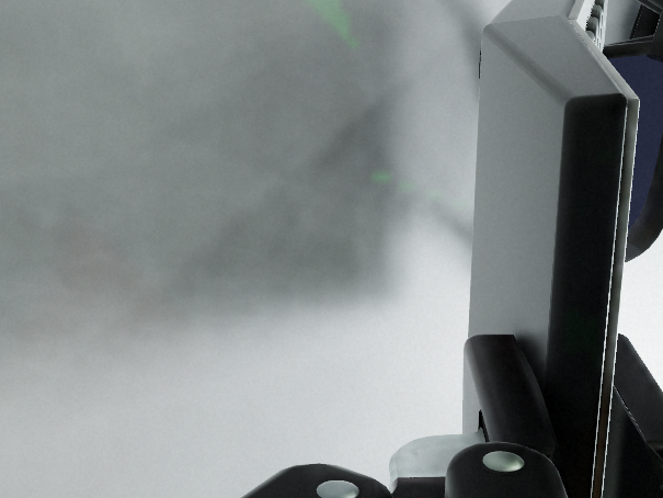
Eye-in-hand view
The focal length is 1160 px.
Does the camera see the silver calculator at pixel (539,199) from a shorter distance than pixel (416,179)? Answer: Yes.
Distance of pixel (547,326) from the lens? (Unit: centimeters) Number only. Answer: 14.5
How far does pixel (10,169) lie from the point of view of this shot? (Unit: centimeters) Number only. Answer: 18.0
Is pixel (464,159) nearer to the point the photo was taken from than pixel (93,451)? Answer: No.
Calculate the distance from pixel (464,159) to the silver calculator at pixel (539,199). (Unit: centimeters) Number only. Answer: 13.7
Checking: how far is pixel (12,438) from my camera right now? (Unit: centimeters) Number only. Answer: 19.3
